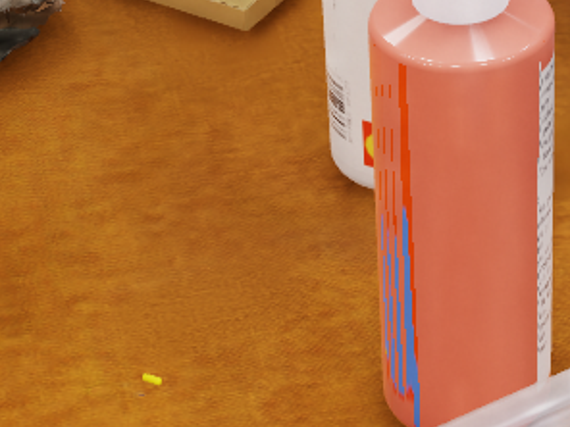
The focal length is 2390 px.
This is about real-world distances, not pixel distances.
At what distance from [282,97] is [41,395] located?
0.570 feet

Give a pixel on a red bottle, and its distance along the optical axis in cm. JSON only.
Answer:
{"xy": [445, 195], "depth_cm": 65.5}

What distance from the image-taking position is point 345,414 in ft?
2.396

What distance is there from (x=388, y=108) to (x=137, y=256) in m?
0.174

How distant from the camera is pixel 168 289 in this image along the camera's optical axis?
0.785m

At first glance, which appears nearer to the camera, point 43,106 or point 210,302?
point 210,302

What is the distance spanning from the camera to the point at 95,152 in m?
0.849

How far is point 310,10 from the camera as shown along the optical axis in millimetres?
915

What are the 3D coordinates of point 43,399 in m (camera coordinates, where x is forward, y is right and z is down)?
(0.745, -0.075, 0.057)

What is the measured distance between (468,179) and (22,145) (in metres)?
0.250

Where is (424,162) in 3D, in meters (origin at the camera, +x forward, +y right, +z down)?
(0.651, 0.038, -0.014)

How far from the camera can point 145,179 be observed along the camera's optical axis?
2.737ft

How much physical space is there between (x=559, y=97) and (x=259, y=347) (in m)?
0.172

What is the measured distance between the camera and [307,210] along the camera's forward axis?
2.671 feet

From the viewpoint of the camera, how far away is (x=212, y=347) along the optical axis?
759 millimetres

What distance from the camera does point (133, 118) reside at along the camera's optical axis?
0.864 meters
